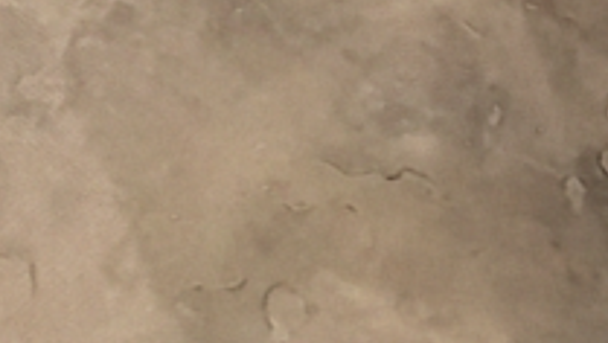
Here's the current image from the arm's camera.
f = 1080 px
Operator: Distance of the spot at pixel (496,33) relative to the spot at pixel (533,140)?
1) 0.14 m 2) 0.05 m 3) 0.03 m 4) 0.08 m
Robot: 1) 0.14 m
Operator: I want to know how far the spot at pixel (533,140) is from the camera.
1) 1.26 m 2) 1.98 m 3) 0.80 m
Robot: 1) 1.26 m
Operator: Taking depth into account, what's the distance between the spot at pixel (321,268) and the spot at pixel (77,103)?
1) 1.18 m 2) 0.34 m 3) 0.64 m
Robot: 2) 0.34 m
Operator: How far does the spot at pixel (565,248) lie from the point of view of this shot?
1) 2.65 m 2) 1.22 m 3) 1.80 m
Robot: 2) 1.22 m
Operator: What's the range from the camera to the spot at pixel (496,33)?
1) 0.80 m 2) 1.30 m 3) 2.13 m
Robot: 2) 1.30 m
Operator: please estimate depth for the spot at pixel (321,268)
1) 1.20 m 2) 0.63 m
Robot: 1) 1.20 m
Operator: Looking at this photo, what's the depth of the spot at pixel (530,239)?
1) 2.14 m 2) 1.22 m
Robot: 2) 1.22 m
